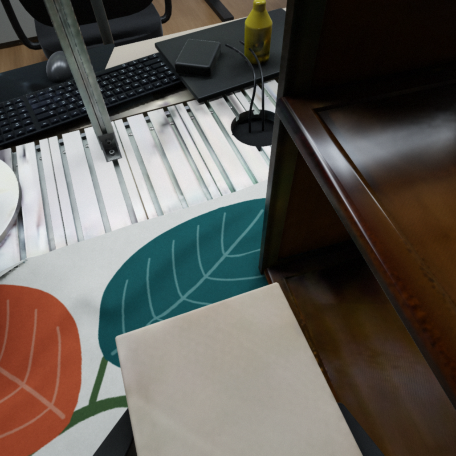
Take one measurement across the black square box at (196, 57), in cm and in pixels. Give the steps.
Physical size: about 7.9 cm
Edge pixels: (179, 55), (217, 60)
Apparent size = sqrt((217 - 179)^2 + (60 - 55)^2) = 38 px
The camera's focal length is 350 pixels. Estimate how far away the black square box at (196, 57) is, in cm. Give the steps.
Distance = focal length * physical size / apparent size = 350 * 7.9 / 38 = 72.8 cm
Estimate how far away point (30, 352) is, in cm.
41.6
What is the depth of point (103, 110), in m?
0.563
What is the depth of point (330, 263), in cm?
46.3
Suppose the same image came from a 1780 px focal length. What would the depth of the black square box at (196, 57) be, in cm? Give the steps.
Distance = focal length * physical size / apparent size = 1780 * 7.9 / 38 = 370.1 cm
